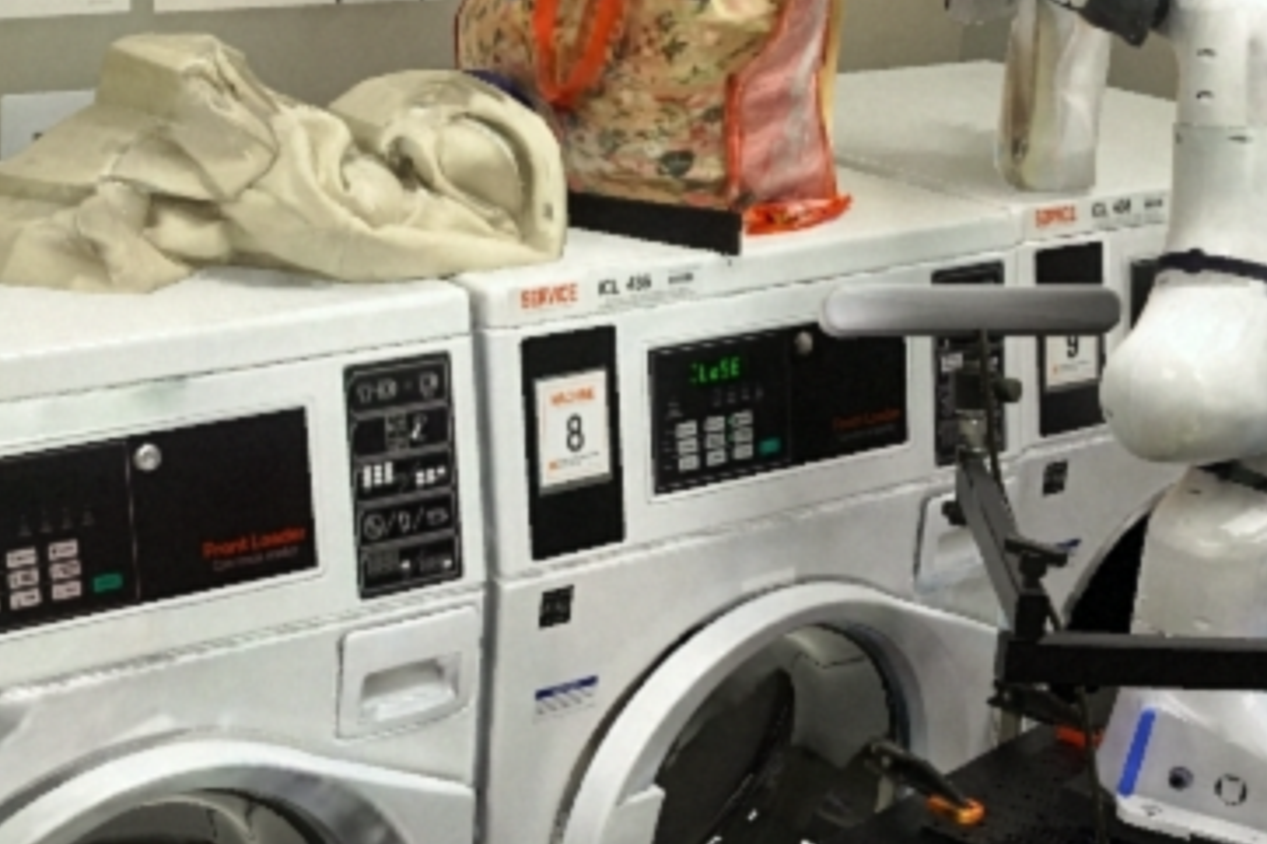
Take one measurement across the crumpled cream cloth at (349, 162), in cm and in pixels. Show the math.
Actual span ≈ 49.0 cm
Endpoints: (0, 162), (563, 162)
Span in pixels = 563 - 0 = 563 px
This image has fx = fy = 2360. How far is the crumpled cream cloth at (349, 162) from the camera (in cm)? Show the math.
Depth = focal length · actual span / span in pixels = 2360 · 49.0 / 563 = 205.4 cm
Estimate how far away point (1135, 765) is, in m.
1.809
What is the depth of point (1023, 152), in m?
2.433
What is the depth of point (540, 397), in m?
2.023
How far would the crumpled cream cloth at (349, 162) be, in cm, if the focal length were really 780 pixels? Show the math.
Depth = focal length · actual span / span in pixels = 780 · 49.0 / 563 = 67.9 cm
